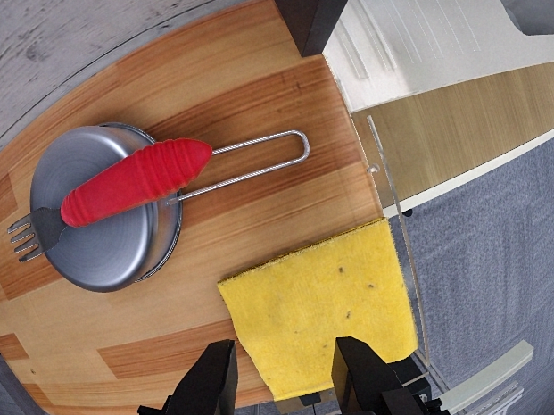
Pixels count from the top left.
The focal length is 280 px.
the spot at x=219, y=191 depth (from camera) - 5.7 inches
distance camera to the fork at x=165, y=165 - 4.2 inches
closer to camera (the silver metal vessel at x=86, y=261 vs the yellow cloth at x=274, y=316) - the silver metal vessel
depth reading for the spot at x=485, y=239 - 31.2 inches
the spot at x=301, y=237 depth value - 5.9 inches
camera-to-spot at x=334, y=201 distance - 5.8 inches
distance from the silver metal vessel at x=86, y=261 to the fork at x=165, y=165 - 2.8 inches
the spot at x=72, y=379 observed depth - 6.6 inches
